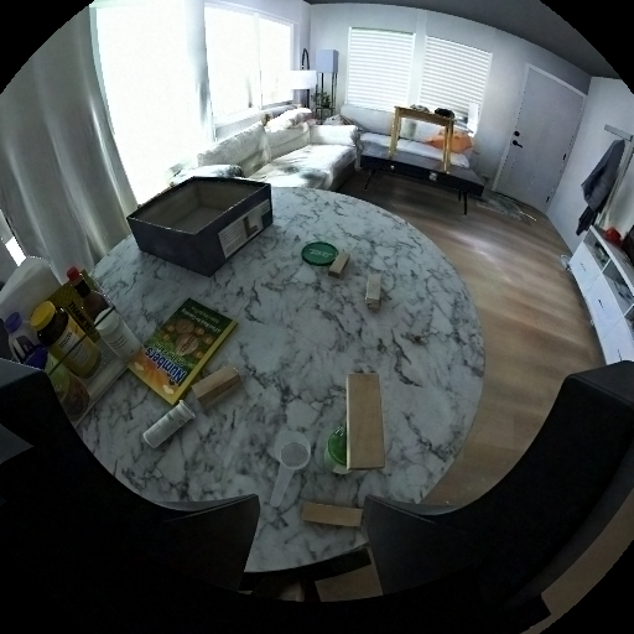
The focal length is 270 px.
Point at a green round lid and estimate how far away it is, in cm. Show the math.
Location: (320, 253)
Edges: (301, 253), (338, 253)
Span in pixels = 338 - 301 = 37 px
Actual span ≈ 8.6 cm
Distance = focal length × actual span / span in pixels = 270 × 8.6 / 37 = 62.8 cm
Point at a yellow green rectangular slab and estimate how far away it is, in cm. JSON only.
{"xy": [185, 346], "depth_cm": 43.5}
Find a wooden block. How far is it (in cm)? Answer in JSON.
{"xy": [359, 396], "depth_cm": 19.3}
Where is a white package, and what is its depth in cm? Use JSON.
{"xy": [35, 287], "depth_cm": 27.7}
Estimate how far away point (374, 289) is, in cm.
50.1
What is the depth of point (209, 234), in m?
0.505
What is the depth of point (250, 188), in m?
0.655
